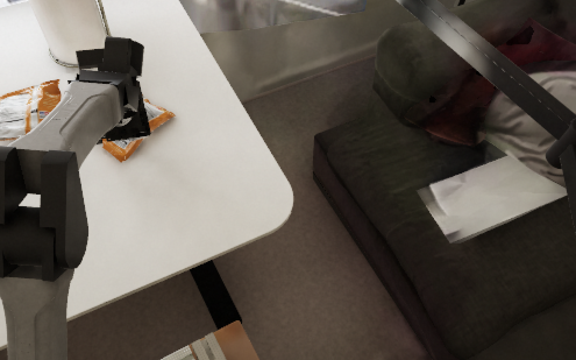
1. Depth-wise, point (20, 311) or point (171, 97): which comes first?
A. point (20, 311)
B. point (171, 97)
A
2. How far off is point (122, 132) from whoever took this picture?
A. 61.2 centimetres
B. 85.9 centimetres
C. 31.0 centimetres
D. 43.6 centimetres
B
3. How far off is point (313, 265) from whoever took this picture?
A. 166.8 centimetres
B. 38.0 centimetres
C. 79.6 centimetres
D. 349.7 centimetres
A
4. distance from camera to point (172, 149)?
A. 188.8 centimetres
B. 97.8 centimetres
C. 364.7 centimetres
D. 50.6 centimetres
B
5. In terms of distance from the camera, does point (61, 6) exceed point (274, 332)?
A. No
B. Yes
A
6. In three-dimensional space, how far apart are point (172, 149) and point (122, 132)?
A. 19.0 centimetres
B. 27.0 centimetres
C. 9.5 centimetres
D. 13.4 centimetres
D
7. Point (20, 311) to point (171, 97), how far?
A. 61.8 centimetres
B. 91.2 centimetres
A
8. How far is point (274, 332) from point (313, 265)?
A. 6.2 centimetres
B. 26.1 centimetres
C. 53.7 centimetres
D. 12.7 centimetres
B
